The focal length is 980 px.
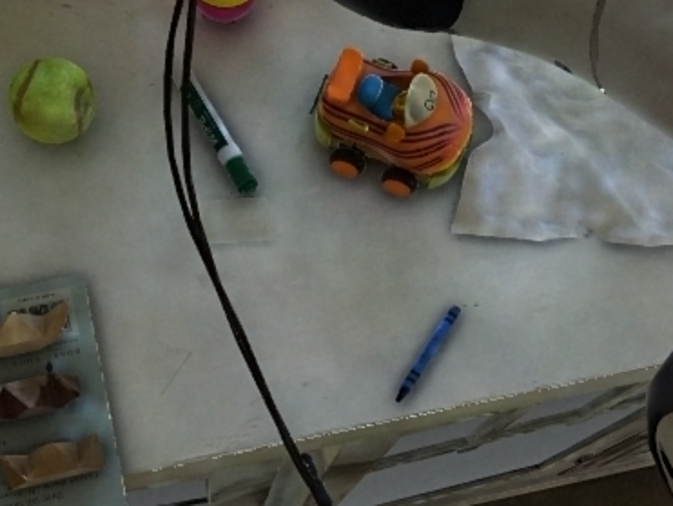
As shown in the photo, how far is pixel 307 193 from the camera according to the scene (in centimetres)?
75.6

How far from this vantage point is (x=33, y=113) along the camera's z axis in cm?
69.6

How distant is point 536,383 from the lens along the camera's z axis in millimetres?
721

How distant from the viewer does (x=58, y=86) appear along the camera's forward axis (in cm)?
69.6

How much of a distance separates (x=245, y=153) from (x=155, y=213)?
86mm

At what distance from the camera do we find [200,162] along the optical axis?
75.5 centimetres

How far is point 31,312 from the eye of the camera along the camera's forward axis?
679 millimetres

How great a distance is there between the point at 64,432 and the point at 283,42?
1.174 feet

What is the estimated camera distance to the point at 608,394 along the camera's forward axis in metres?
1.008

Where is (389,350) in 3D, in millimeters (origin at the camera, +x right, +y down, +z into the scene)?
(38, 72, 717)

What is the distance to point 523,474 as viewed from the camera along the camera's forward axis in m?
1.620

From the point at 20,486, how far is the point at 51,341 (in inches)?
3.87

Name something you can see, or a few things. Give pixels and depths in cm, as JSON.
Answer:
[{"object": "orange toy car", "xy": [387, 127], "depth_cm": 72.6}, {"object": "green tennis ball", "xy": [68, 95], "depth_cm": 69.9}]

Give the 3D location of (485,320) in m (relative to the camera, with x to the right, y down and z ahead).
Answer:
(0.110, 0.050, 0.735)

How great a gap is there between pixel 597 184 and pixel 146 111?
35.6cm
